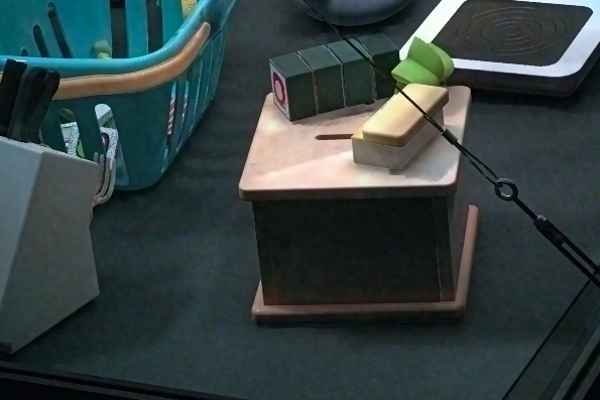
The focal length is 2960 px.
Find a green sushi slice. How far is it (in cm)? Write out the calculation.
Position in the image: (293, 73)
Edge pixels: (289, 54), (297, 120)
Size in the image = sqrt((297 - 289)**2 + (120 - 54)**2) = 66 px
True size ~ 4.9 cm
Distance = focal length * true size / size in the image = 2960 * 4.9 / 66 = 219.8 cm
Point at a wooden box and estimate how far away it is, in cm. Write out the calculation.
Position in the image: (402, 233)
Edge pixels: (356, 104), (361, 323)
Size in the image = sqrt((361 - 356)**2 + (323 - 104)**2) = 219 px
True size ~ 16.2 cm
Distance = focal length * true size / size in the image = 2960 * 16.2 / 219 = 219.0 cm
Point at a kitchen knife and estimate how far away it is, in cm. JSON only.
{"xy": [31, 78], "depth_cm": 206.8}
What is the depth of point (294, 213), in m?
2.038
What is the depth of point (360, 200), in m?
2.028
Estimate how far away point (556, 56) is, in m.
2.343
